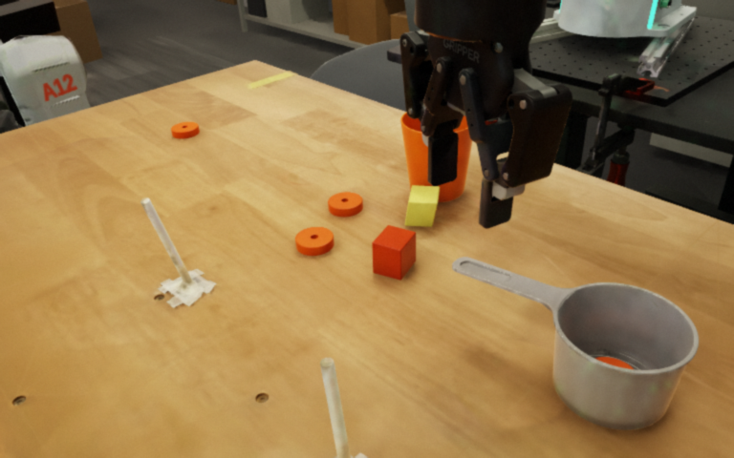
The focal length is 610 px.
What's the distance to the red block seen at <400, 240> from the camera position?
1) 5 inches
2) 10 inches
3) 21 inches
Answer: 3
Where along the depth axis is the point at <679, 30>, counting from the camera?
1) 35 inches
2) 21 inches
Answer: 1
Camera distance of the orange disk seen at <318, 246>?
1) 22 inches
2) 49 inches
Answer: 1
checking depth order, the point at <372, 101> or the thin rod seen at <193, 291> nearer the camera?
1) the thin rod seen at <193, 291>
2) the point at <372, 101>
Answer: 1
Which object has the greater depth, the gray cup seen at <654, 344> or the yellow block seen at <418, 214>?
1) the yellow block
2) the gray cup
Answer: 1
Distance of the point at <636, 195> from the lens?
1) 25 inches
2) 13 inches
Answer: 1
